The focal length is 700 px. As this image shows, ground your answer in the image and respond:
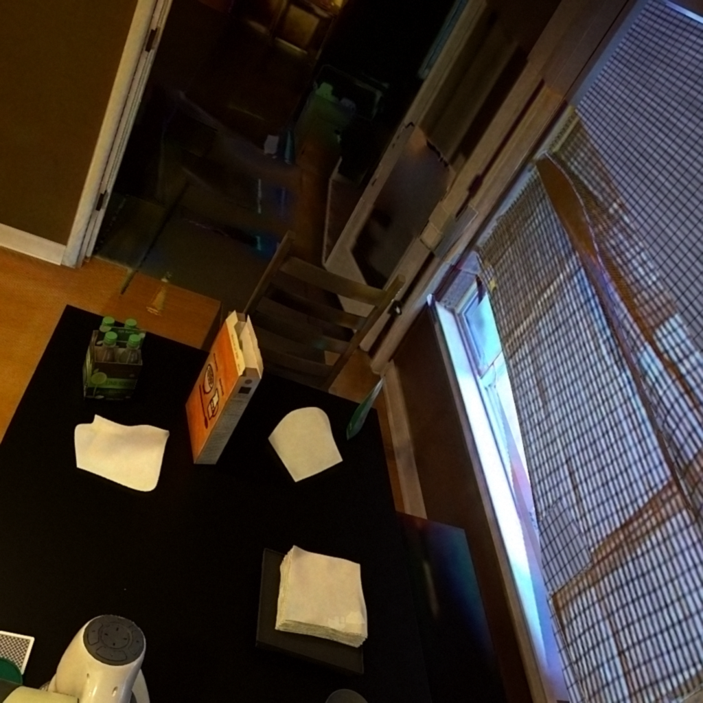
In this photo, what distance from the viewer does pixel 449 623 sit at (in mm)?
2020

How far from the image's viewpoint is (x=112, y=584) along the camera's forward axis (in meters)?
1.317

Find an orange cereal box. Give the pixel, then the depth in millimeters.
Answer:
[226, 399], 1528 millimeters

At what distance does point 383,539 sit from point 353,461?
25.1cm

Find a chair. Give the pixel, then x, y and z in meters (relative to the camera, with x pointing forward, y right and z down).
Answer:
[280, 354], at (2.424, -0.246, 0.011)

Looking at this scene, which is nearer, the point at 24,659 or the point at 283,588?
the point at 24,659

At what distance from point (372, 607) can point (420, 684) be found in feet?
0.605

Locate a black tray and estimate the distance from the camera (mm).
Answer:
(291, 644), 1353 mm

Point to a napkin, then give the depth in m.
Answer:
[298,452], 1.815 m

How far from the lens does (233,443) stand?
1.747m

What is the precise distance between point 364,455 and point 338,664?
2.202 ft

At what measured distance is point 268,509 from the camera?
163.9 cm

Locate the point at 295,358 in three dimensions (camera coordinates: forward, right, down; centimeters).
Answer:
(244.2, -19.5, 2.5)

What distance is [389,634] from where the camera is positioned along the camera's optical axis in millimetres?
1528

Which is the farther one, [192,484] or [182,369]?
[182,369]

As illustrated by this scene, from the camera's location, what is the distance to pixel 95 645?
759 millimetres

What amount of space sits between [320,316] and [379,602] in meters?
1.006

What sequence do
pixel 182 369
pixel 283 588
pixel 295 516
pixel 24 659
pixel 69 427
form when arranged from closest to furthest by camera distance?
pixel 24 659 → pixel 283 588 → pixel 69 427 → pixel 295 516 → pixel 182 369

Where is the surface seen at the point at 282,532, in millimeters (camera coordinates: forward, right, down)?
(1605, -158, 415)

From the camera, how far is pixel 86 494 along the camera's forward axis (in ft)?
4.720

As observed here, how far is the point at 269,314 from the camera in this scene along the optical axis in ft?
9.162
